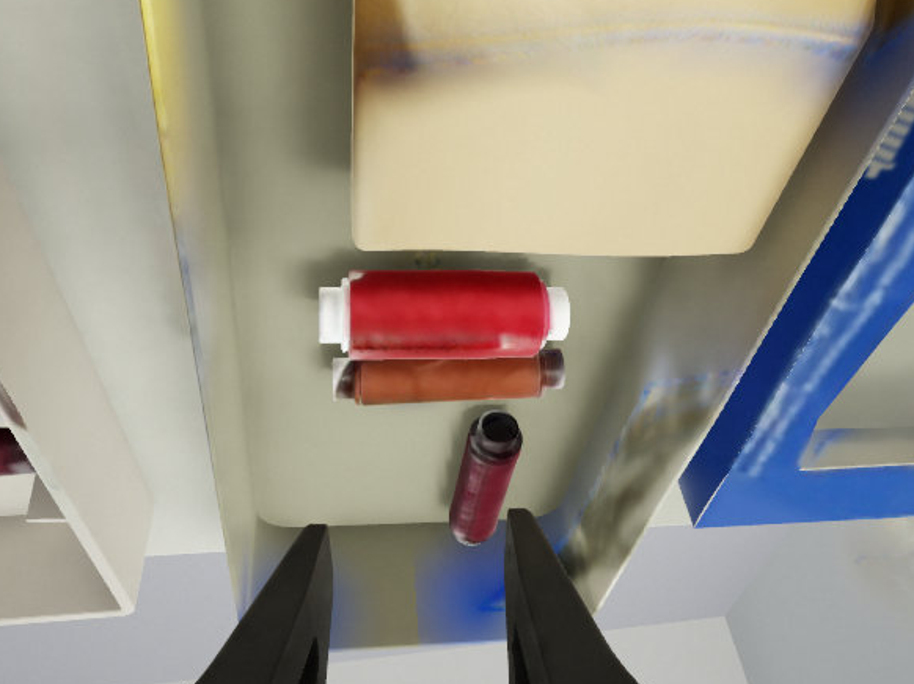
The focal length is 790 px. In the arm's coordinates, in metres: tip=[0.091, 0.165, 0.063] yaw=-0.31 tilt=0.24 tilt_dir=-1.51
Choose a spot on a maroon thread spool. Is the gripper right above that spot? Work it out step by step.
Maroon thread spool: pixel (486, 480)
Where the gripper would land: (393, 202)
Gap right in the picture ≈ 0.022 m
Gap up in the picture ≈ -0.096 m
Picture right, in the arm's axes = (cos(yaw), sin(yaw)) = (cos(-0.31), sin(-0.31)) = (0.952, -0.305)
Picture up, in the arm's axes = (-sin(yaw), cos(yaw)) = (0.305, 0.952)
Move = gap right * picture right + gap up * picture up = 0.022 * (0.952, -0.305) + (-0.096) * (0.305, 0.952) = (-0.008, -0.098) m
Goal = tip + move = (0.091, 0.165) + (-0.008, -0.098) = (0.083, 0.067) m
Length of the move = sqrt((-0.008)^2 + (-0.098)^2) = 0.098 m
Lined up (within 0.02 m)? 0.098 >= 0.02, so no
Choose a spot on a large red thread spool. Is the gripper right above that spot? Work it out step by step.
Large red thread spool: pixel (457, 327)
Where the gripper would land: (393, 202)
Gap right in the picture ≈ 0.013 m
Gap up in the picture ≈ -0.021 m
Picture right, in the arm's axes = (cos(yaw), sin(yaw)) = (cos(-0.31), sin(-0.31)) = (0.952, -0.305)
Picture up, in the arm's axes = (-sin(yaw), cos(yaw)) = (0.305, 0.952)
Move = gap right * picture right + gap up * picture up = 0.013 * (0.952, -0.305) + (-0.021) * (0.305, 0.952) = (0.006, -0.024) m
Goal = tip + move = (0.091, 0.165) + (0.006, -0.024) = (0.097, 0.141) m
Length of the move = sqrt(0.006^2 + (-0.024)^2) = 0.025 m
Lined up (within 0.02 m)? 0.025 >= 0.02, so no
